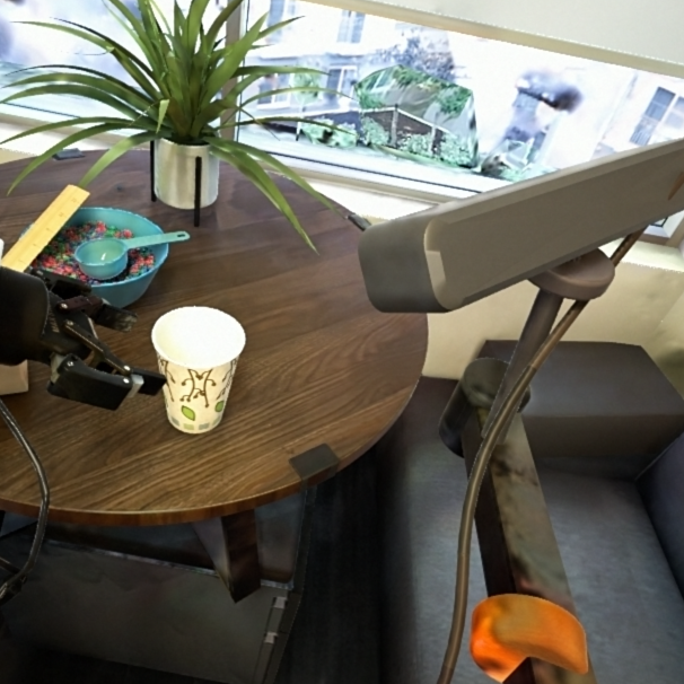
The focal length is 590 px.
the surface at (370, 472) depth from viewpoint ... 190.1 centimetres
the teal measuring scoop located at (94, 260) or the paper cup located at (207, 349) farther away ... the teal measuring scoop
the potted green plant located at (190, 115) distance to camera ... 80.6 centimetres
